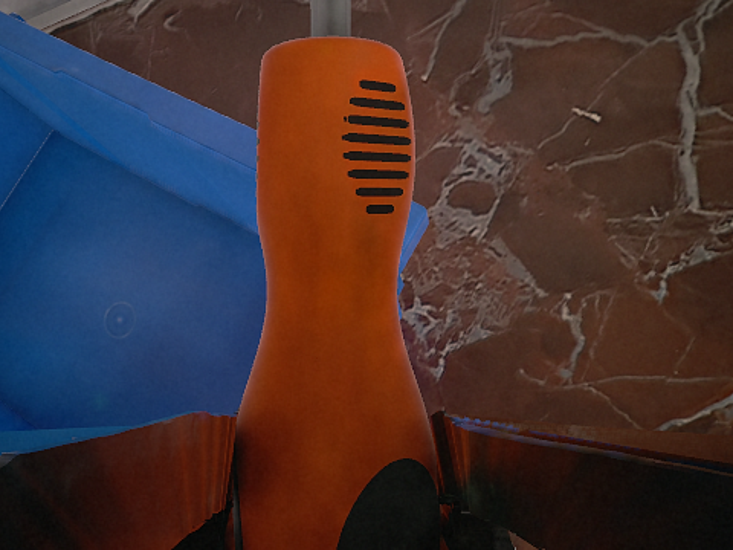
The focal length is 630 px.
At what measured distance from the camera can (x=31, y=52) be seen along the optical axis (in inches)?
7.46

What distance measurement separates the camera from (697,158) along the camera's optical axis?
0.864ft

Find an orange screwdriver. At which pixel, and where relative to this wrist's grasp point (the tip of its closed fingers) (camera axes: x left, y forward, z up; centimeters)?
[333, 242], offset (-0.1, -1.9, 3.3)

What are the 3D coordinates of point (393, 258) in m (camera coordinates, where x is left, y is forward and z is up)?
(-0.003, 0.084, 0.002)

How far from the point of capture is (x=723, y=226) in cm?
25.5

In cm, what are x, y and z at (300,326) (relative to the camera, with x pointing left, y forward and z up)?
(0.9, 8.1, -0.7)

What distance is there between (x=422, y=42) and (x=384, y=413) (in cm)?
25.1

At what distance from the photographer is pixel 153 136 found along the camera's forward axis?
203mm

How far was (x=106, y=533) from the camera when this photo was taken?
0.036 meters

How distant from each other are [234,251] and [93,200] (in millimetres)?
80

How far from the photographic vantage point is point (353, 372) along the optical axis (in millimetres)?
80

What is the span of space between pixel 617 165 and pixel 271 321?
0.222 m

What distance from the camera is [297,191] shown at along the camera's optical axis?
0.253 feet

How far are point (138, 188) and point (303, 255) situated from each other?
243mm

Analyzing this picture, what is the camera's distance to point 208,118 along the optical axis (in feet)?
0.569

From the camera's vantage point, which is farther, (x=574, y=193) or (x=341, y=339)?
(x=574, y=193)

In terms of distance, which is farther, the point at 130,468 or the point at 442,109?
the point at 442,109
